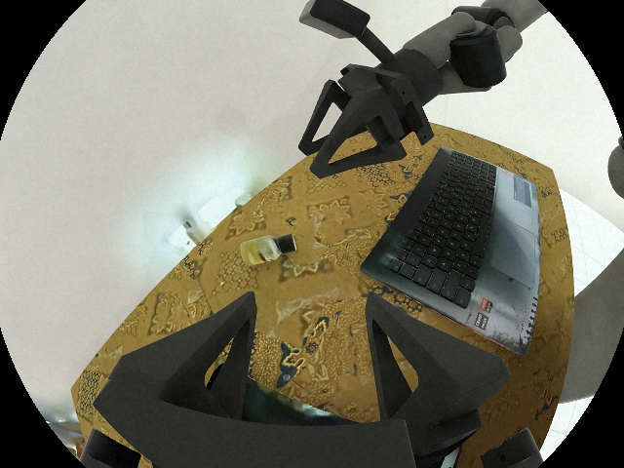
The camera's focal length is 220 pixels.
[INFO] 3D dist the small bottle at pixel x=261, y=254 to the keyboard assembly at pixel x=486, y=239 (millimeters): 300
[INFO] dist the spot at pixel x=440, y=298 to the spot at pixel x=507, y=211 (millimeters): 213
[INFO] range to the small bottle at pixel x=261, y=254 (millimeters): 271
[INFO] the keyboard assembly at pixel x=486, y=239 depth (millimeters): 241
[INFO] real distance the spot at pixel x=527, y=281 to the spot at pixel x=292, y=423 (millimeters): 313
[INFO] the spot at pixel x=448, y=191 camera range (millimeters): 312
[INFO] distance between the spot at pixel x=508, y=279 and the spot at pixel x=448, y=191 (millimeters): 170
[INFO] the spot at pixel x=440, y=298 camera depth (millimeters): 209
